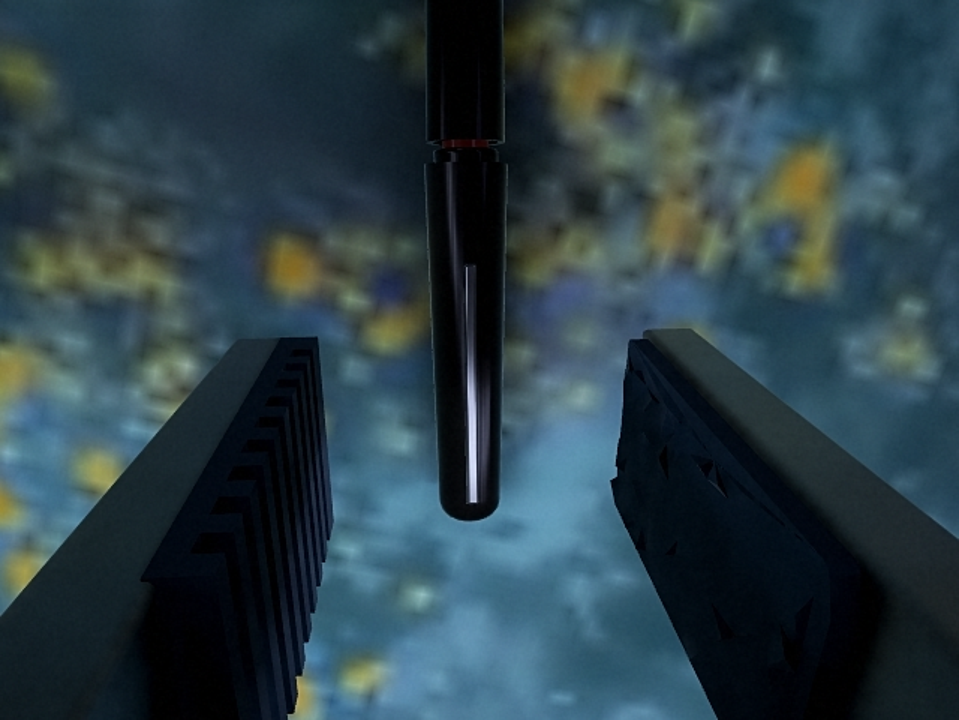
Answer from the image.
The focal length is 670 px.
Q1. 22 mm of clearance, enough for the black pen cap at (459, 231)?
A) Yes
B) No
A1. A)

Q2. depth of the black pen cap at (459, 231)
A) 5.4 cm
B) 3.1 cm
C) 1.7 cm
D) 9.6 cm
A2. D)

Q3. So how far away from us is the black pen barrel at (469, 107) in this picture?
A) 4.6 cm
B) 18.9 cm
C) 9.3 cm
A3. C)

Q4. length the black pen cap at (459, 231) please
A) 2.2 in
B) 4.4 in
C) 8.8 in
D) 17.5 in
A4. A)

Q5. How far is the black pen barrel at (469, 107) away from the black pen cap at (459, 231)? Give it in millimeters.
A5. 17 mm

